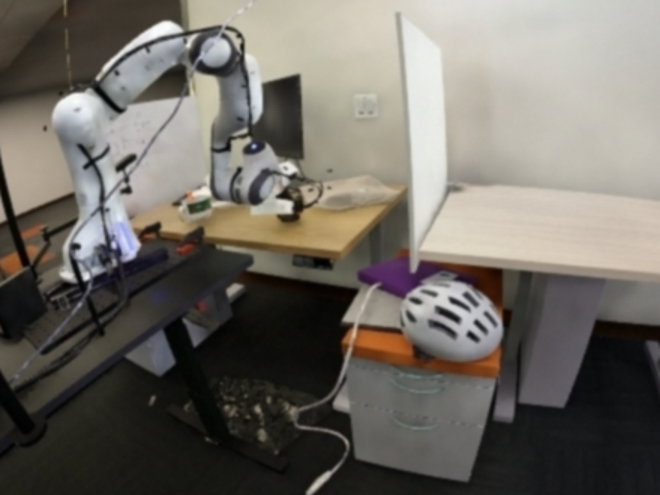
Input: Is the plastic bag near column 363, row 185 less than 200 centimeters away from where the picture was taken? Return JSON.
Output: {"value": true}
Input: Distance from camera: which is greater, the pedestal near column 384, row 399 or the spot at column 252, row 333? Return JSON.
Output: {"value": "spot at column 252, row 333"}
Input: Checking: how far is the spot at column 533, row 461 from my camera right now (centimetres)? Return JSON.
Output: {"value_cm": 96.4}
Input: Please tell me whether the spot at column 411, row 194 or the white helmet near column 471, row 323 is farther from the camera. Return JSON.
Output: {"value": "spot at column 411, row 194"}
